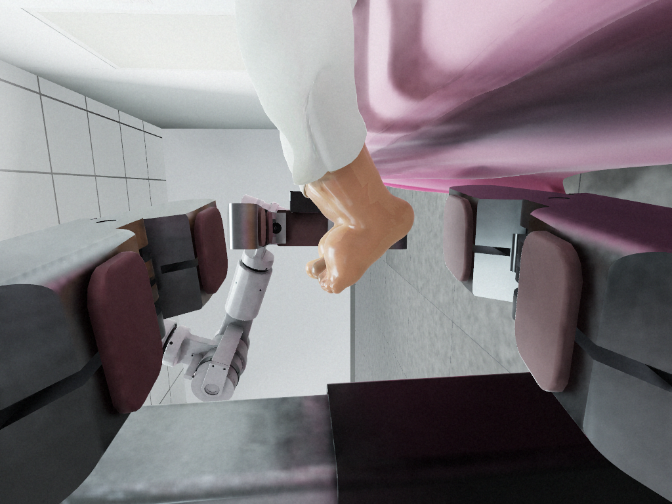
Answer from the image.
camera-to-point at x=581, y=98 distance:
21.9 cm.
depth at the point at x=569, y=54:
12.5 cm.
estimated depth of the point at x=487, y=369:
158.6 cm.
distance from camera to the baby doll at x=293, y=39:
13.1 cm.
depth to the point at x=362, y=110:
24.6 cm.
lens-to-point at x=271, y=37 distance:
13.2 cm.
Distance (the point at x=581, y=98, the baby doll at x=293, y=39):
19.2 cm.
